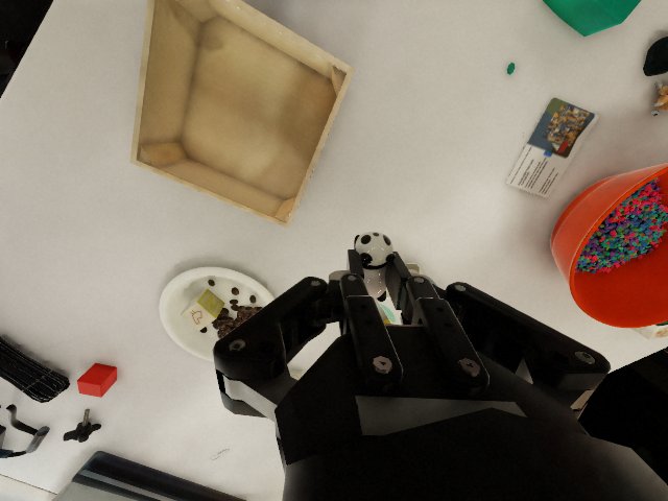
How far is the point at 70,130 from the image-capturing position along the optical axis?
240 mm

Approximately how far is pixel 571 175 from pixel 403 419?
13.07 inches

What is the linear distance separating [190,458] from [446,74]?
711 millimetres

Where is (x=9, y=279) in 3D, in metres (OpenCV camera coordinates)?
(-0.393, 0.035, 0.307)

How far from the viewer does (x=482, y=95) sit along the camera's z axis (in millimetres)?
234

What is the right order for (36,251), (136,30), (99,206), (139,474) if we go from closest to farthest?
(136,30) < (99,206) < (36,251) < (139,474)

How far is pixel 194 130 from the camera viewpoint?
0.24 metres

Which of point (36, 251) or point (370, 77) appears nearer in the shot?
point (370, 77)

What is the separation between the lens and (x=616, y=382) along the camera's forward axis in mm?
1141

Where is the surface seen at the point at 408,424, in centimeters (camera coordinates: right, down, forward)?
(1.8, 4.3, 6.2)

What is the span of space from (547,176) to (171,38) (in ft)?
1.17

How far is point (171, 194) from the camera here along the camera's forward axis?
268 millimetres

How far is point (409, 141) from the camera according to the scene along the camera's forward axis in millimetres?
250

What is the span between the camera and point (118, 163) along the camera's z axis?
253 mm

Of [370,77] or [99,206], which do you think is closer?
[370,77]

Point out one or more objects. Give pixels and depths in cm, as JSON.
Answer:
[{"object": "orange bowl", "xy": [629, 304], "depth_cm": 28.1}, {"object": "printed paper card", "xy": [544, 165], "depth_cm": 26.0}, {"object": "white plate", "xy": [190, 338], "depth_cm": 33.8}, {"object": "letter block", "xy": [194, 314], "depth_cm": 29.7}, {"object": "light wooden box", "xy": [261, 85], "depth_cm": 22.4}]

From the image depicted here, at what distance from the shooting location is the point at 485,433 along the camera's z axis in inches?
1.47

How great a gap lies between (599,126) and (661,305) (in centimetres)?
20.3
